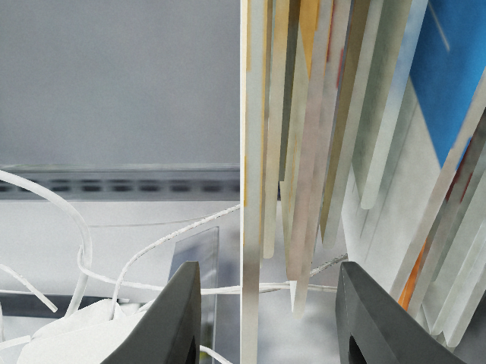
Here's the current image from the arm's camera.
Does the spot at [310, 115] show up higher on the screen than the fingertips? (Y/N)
Y.

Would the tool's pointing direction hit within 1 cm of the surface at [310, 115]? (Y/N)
N

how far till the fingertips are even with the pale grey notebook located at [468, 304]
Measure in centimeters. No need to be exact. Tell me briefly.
I'd say 4 cm.

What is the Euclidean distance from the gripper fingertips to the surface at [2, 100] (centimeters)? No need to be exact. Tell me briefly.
I'd put it at 36 cm.

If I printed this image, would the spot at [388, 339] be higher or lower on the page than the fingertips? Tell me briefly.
In the image, the spot at [388, 339] appears lower than the fingertips.

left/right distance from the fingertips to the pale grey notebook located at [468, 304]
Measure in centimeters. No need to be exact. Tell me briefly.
It comes to 7 cm to the right.

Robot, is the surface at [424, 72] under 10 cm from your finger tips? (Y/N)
Y

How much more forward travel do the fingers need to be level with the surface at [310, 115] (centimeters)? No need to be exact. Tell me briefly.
That'd be 3 cm.

